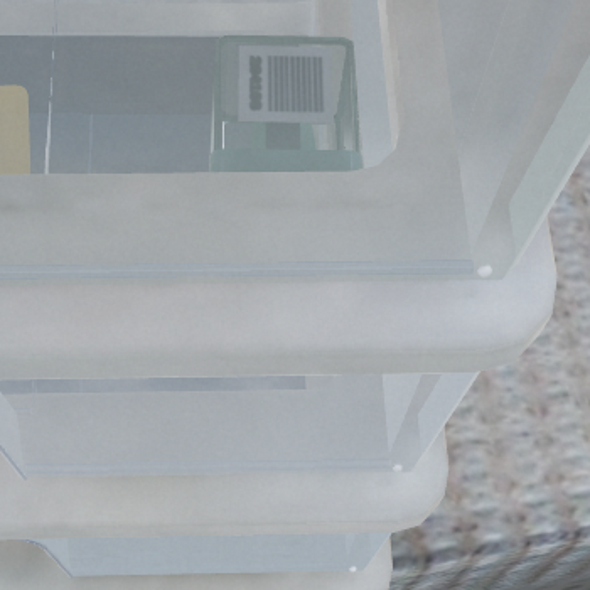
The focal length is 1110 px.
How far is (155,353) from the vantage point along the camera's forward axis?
11.6 cm

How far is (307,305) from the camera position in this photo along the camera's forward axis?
4.70 inches

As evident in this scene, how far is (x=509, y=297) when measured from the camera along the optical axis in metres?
0.12

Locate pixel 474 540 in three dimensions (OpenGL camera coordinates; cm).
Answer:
(3.9, -5.4, -24.3)

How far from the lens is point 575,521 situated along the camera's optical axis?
0.25 m

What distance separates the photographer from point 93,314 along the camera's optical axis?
0.12 metres

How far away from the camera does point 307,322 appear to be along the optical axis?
0.388 ft

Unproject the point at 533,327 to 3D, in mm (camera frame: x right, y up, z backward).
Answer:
(25, -4, -120)

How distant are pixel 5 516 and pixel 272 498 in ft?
0.14

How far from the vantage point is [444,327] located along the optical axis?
0.391 feet

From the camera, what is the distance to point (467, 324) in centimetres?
11.9

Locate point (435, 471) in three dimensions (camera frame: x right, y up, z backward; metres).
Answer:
(0.022, -0.028, -0.177)

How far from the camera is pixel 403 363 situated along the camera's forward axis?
12.1 centimetres
